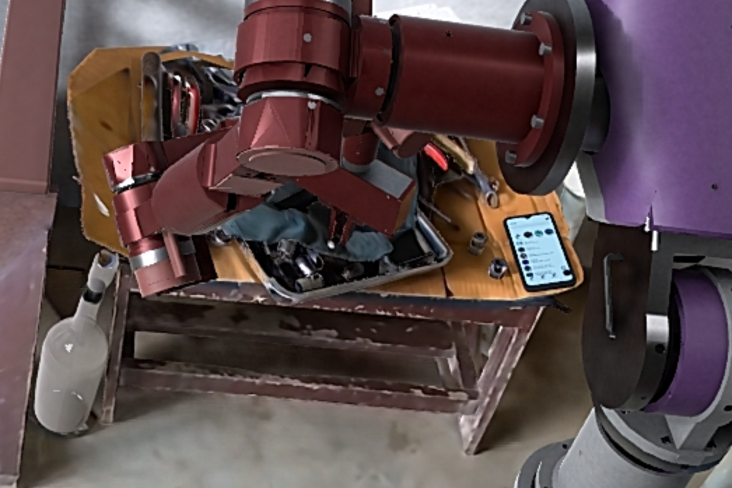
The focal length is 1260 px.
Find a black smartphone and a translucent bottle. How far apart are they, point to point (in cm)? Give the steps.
Black smartphone: pixel (540, 242), depth ~ 194.5 cm
Translucent bottle: pixel (86, 364), depth ~ 192.6 cm
Offset across the image ~ 72.4 cm
Depth offset = 194.5 - 192.6 = 1.9 cm
Straight-line distance = sqrt(offset across the image**2 + depth offset**2) = sqrt(72.4**2 + 1.9**2) = 72.4 cm
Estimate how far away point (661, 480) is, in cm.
109.6
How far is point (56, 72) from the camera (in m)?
1.709
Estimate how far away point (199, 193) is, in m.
1.105
